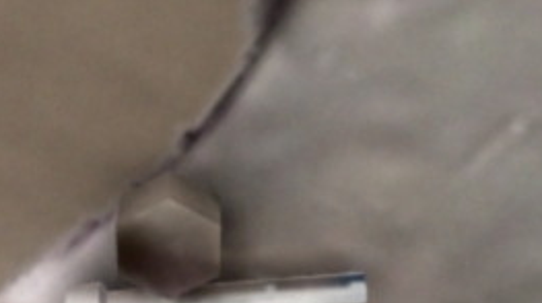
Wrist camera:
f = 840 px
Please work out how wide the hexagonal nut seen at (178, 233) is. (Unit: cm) 1.6 cm
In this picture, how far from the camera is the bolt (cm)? 13.8 cm
